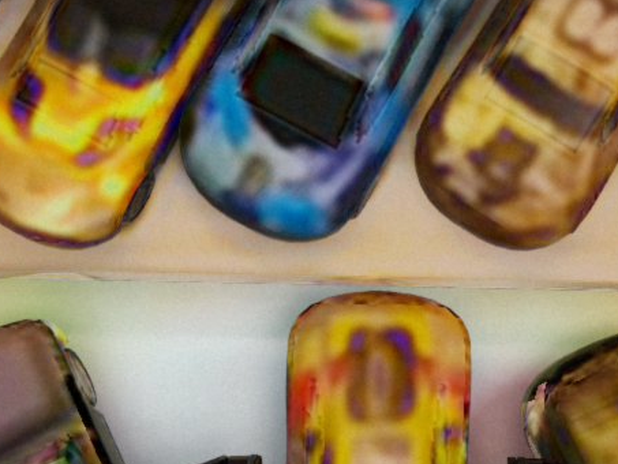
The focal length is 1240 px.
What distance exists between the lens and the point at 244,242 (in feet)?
0.67

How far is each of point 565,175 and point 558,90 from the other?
0.01 metres

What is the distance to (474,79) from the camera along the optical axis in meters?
0.19

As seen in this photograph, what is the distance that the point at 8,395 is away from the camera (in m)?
0.20

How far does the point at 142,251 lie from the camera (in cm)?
20.6

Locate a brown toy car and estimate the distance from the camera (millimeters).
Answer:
(543,119), 190 millimeters

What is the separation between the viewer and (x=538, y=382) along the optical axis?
0.663 feet

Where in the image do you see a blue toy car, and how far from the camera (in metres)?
(367, 7), 0.189 metres

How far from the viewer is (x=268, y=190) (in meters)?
0.20

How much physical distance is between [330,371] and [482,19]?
0.07 m

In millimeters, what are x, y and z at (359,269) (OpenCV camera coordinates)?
(8, 6, 203)

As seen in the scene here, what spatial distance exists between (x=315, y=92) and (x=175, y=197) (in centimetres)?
3.2

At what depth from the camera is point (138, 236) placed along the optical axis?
0.21 m

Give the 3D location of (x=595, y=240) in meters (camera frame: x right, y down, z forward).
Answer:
(0.047, 0.001, 0.202)

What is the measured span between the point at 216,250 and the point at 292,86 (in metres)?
0.03

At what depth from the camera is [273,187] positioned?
195 millimetres
